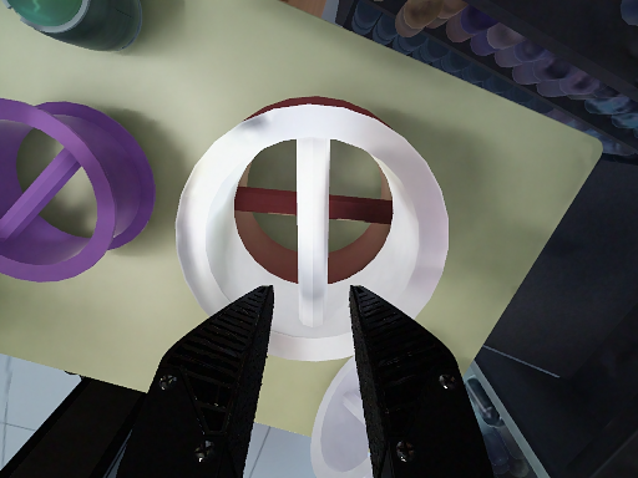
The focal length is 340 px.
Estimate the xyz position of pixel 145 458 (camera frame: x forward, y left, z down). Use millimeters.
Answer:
(82, 41, 52)

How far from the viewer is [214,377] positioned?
4.10 inches

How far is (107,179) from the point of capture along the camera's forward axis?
0.231 metres

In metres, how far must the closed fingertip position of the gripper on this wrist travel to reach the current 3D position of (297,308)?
0.069

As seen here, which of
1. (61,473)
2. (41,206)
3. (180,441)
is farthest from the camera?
(61,473)

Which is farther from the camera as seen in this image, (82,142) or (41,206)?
(41,206)

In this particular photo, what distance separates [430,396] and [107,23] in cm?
27.4

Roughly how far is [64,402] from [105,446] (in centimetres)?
13.0

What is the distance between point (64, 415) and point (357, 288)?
75.4cm

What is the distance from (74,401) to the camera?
2.175 ft

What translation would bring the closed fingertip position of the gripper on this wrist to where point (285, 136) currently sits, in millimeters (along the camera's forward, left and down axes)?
(1, 11, -68)

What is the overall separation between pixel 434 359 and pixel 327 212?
95 millimetres

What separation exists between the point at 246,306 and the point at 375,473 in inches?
2.66

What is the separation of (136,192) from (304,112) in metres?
0.202

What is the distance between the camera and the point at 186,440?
0.085 metres

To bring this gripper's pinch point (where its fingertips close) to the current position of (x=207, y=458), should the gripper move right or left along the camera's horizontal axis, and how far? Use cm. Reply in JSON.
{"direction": "left", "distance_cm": 2.3}

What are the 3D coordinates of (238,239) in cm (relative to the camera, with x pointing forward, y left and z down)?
(22.9, 5.4, 0.0)

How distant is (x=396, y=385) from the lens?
98 mm

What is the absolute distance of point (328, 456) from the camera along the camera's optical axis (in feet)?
1.003

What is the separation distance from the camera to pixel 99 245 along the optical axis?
0.813ft

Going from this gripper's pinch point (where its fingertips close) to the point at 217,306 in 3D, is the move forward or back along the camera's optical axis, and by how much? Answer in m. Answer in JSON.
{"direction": "forward", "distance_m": 0.029}

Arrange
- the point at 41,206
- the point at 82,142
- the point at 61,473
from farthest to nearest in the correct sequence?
1. the point at 61,473
2. the point at 41,206
3. the point at 82,142

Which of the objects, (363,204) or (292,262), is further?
(292,262)

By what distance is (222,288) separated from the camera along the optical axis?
180 millimetres

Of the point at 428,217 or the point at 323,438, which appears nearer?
the point at 428,217

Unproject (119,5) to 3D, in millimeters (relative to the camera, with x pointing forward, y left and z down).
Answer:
(221, 129, -150)

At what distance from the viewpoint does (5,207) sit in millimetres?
278
